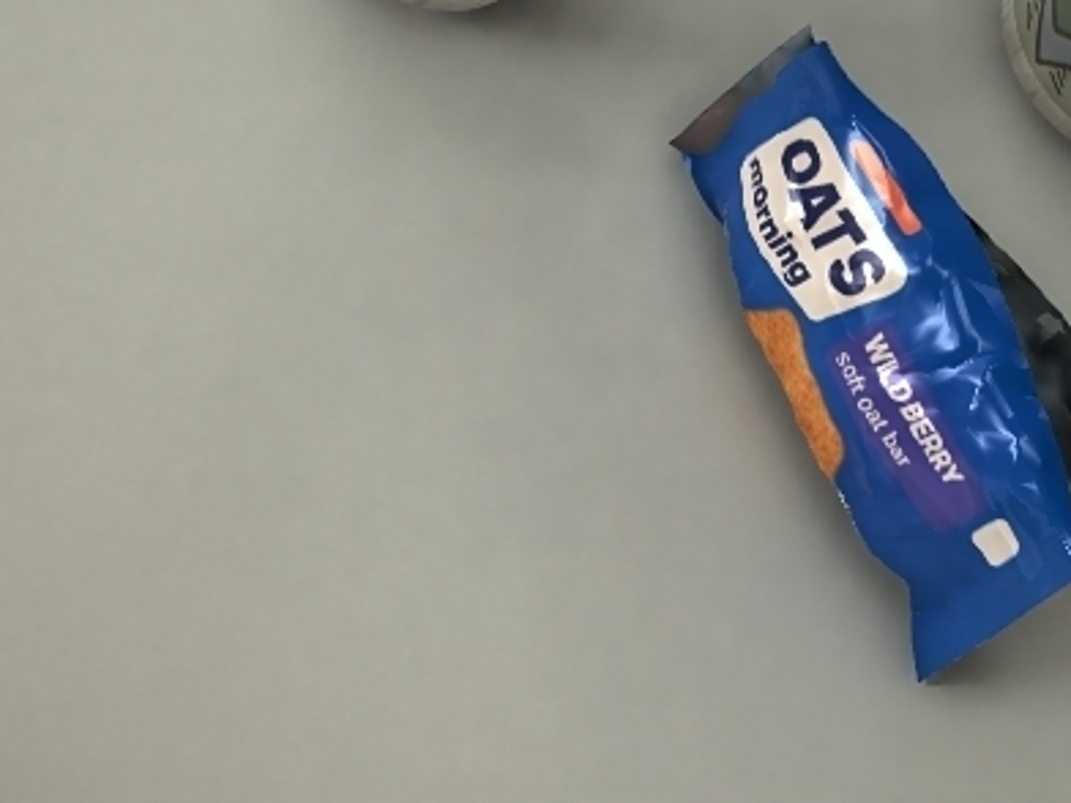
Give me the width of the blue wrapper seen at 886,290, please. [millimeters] 57
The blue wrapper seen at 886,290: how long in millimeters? 128
